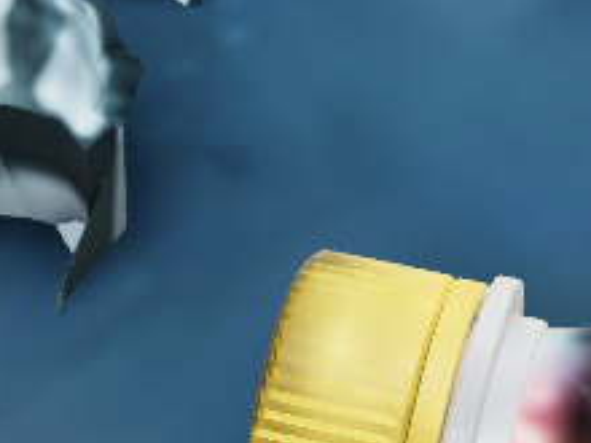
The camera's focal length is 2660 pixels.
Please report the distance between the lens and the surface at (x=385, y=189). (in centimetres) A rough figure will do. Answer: 33 cm.
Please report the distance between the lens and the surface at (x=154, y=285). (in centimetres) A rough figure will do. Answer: 32 cm.
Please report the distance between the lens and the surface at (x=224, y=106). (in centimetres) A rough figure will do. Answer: 34 cm.
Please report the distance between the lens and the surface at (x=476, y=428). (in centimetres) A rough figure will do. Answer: 26 cm.
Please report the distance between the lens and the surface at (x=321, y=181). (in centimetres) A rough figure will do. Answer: 33 cm.
